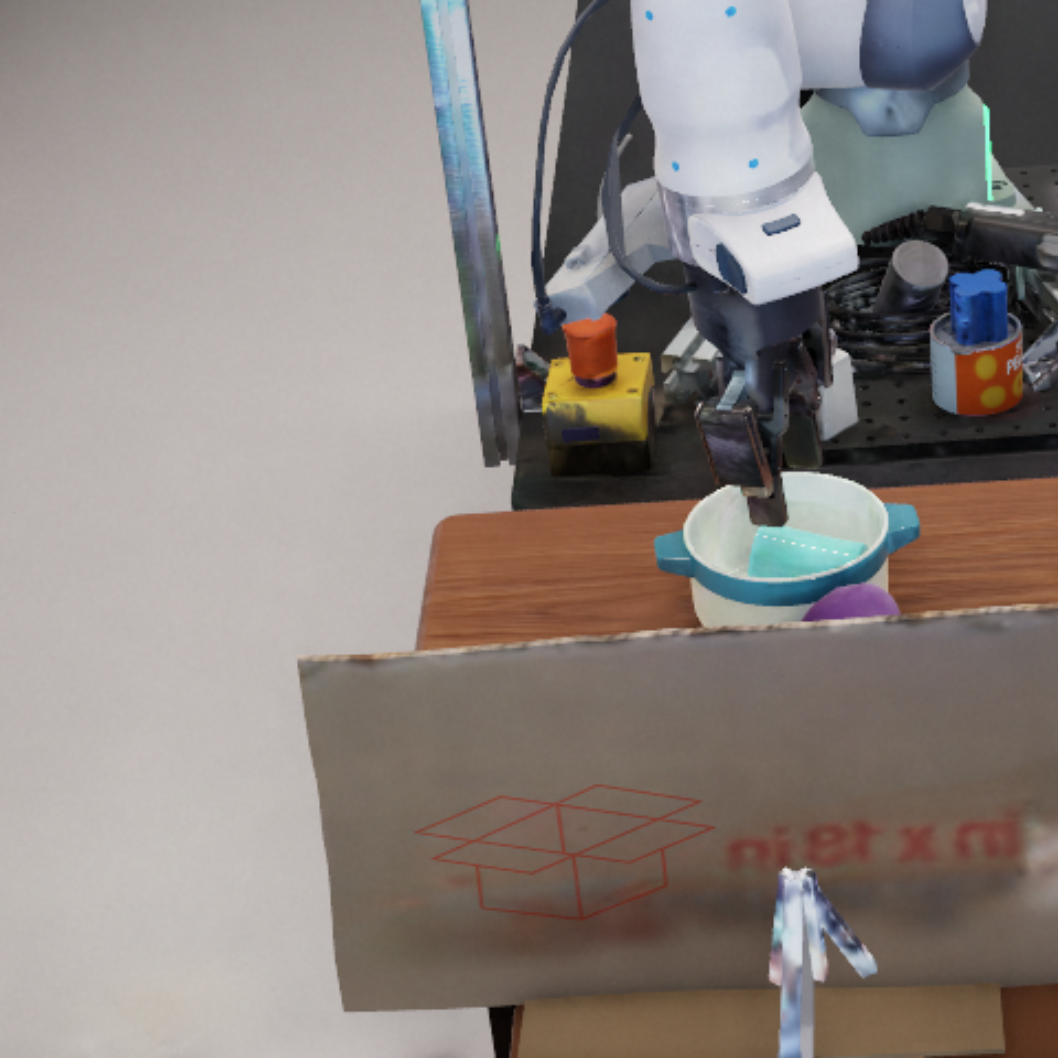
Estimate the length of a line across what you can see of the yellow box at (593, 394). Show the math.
Actual size ~ 8.4 cm
Edge pixels: (542, 398), (654, 390)
Size in pixels = sqrt((654 - 542)**2 + (398 - 390)**2) = 112 px
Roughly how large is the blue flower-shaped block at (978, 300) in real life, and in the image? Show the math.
Actual size ~ 5.1 cm
Edge pixels: (978, 271), (978, 343)
Size in pixels = 343 - 271 = 72 px
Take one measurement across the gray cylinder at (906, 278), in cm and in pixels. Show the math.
Actual size ~ 4.3 cm
Edge pixels: (886, 271), (940, 292)
Size in pixels = sqrt((940 - 886)**2 + (292 - 271)**2) = 58 px
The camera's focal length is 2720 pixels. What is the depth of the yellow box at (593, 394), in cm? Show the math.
Distance from the camera = focal length * actual size / size in pixels = 2720 * 8.4 / 112 = 204.0 cm
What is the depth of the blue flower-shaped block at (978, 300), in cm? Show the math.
Distance from the camera = focal length * actual size / size in pixels = 2720 * 5.1 / 72 = 192.7 cm
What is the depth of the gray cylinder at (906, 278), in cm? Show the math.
Distance from the camera = focal length * actual size / size in pixels = 2720 * 4.3 / 58 = 201.7 cm
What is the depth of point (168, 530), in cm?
334.8
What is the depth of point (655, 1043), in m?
1.52
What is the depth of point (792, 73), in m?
1.45
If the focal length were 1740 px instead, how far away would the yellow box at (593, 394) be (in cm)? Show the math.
Distance from the camera = focal length * actual size / size in pixels = 1740 * 8.4 / 112 = 130.5 cm
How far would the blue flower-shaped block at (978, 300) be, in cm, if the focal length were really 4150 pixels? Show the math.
Distance from the camera = focal length * actual size / size in pixels = 4150 * 5.1 / 72 = 294.0 cm
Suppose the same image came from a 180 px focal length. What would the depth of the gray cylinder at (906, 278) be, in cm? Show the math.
Distance from the camera = focal length * actual size / size in pixels = 180 * 4.3 / 58 = 13.3 cm
